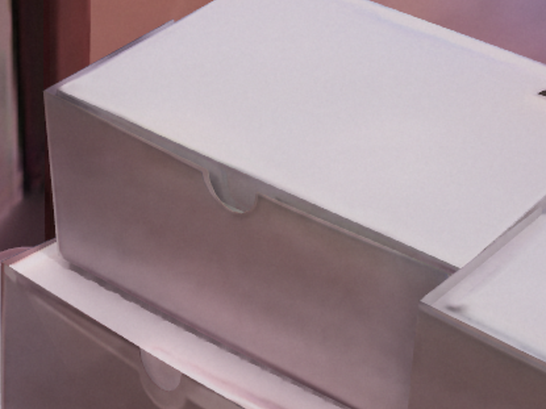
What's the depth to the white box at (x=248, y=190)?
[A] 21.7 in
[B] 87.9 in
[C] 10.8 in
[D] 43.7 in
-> A
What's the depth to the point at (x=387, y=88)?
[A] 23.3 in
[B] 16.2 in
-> A
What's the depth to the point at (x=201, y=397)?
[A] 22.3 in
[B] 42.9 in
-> A
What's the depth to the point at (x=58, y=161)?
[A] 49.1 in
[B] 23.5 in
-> B
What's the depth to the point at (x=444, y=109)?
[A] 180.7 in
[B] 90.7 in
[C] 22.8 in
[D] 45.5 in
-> C
